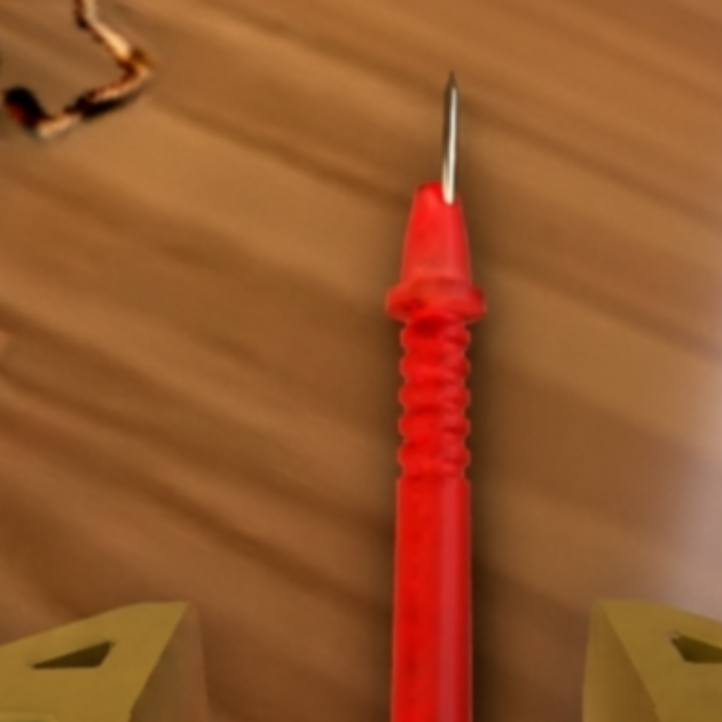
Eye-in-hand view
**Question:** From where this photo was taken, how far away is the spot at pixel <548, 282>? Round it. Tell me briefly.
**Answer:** Maybe 12 cm.

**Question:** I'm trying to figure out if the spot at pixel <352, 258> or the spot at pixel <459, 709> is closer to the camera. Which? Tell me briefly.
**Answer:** The spot at pixel <459, 709>, it seems.

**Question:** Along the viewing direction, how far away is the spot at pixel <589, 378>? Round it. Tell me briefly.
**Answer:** Maybe 12 cm.

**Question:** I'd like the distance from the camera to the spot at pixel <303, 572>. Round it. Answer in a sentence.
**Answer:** It's roughly 12 cm from the lens.

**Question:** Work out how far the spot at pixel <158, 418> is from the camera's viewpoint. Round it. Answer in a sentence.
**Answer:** I'd say 12 cm.

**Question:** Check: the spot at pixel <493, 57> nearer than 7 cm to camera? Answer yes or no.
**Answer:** no

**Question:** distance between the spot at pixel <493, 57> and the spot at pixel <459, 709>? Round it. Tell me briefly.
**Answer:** Straight line: 8 cm.

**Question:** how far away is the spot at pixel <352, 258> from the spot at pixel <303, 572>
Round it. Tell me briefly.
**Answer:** Roughly 4 cm.

